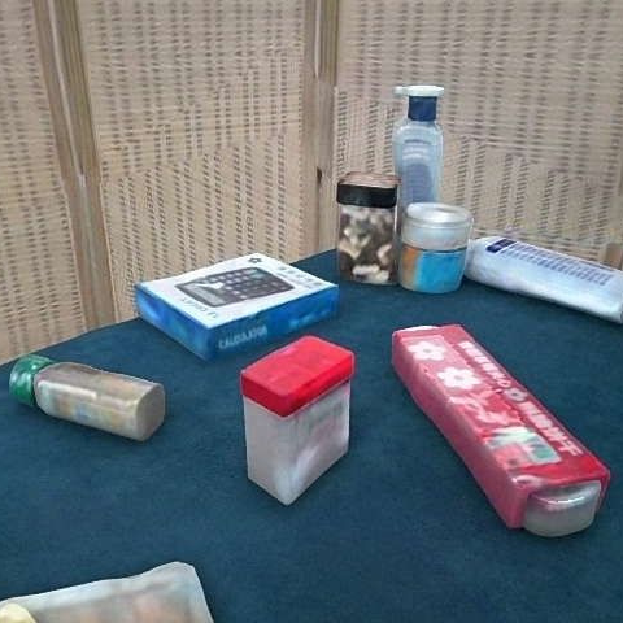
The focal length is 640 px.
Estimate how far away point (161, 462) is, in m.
0.415
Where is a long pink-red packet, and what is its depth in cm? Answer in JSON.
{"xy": [526, 486], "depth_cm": 34.7}
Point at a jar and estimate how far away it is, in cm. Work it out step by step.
Pixel: (431, 268)
Opposite edges: (398, 266), (463, 270)
Apparent size = √((463 - 398)² + (270 - 266)²) = 65 px
Real size ≈ 6.6 cm
Distance = focal length × real size / apparent size = 640 × 6.6 / 65 = 65.0 cm
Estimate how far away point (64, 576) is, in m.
0.331
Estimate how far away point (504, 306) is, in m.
0.633
